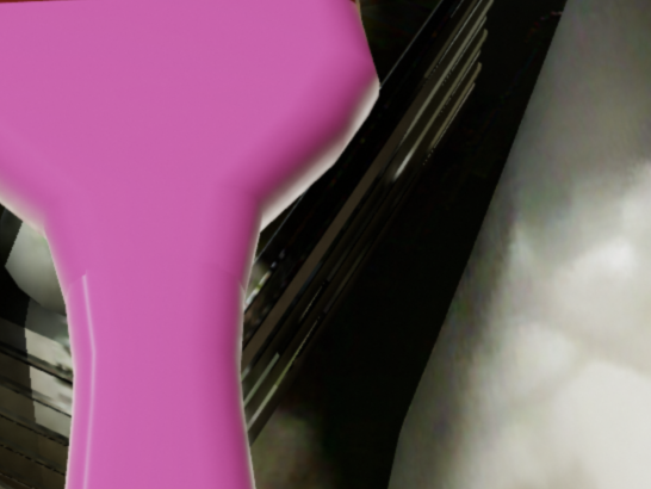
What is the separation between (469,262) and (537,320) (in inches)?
1.29

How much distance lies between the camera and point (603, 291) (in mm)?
402

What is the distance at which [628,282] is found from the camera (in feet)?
1.29

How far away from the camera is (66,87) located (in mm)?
136

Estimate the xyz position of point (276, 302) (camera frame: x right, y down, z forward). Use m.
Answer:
(-0.016, 0.019, 0.543)

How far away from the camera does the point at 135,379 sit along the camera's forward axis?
0.12 m

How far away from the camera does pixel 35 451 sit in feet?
1.77

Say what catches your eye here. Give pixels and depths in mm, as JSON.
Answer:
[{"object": "purple handled brush", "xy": [131, 42], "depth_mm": 139}]

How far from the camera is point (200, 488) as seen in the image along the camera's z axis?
118 millimetres

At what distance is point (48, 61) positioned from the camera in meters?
0.14

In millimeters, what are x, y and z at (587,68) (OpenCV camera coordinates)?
(62, -42, 398)

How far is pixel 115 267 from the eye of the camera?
0.13 m
